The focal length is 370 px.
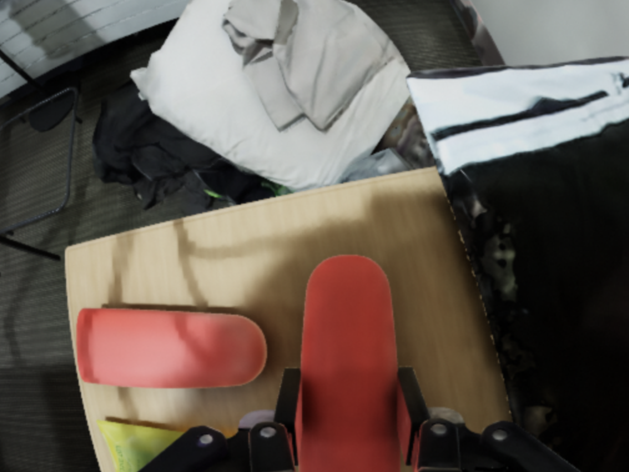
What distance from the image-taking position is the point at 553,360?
147 millimetres

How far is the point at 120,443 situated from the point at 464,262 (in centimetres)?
21.4

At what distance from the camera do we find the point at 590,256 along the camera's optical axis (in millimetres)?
152

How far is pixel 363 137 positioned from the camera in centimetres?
73.4

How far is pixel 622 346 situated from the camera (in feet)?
0.464

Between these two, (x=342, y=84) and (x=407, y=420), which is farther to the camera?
(x=342, y=84)

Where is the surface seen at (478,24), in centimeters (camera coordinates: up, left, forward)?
(70.7, -53.8, 100.1)

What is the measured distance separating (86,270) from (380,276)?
0.173m

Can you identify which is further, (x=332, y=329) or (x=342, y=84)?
(x=342, y=84)

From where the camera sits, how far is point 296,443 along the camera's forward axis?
0.110 m

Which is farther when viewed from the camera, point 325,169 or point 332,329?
point 325,169

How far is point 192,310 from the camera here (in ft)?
0.611

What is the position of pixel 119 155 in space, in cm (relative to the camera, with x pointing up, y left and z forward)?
(21.4, 52.9, 88.5)

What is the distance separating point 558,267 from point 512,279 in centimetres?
2.6

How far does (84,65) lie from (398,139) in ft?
4.133

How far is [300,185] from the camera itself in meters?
0.797

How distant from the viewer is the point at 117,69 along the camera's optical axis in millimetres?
1157
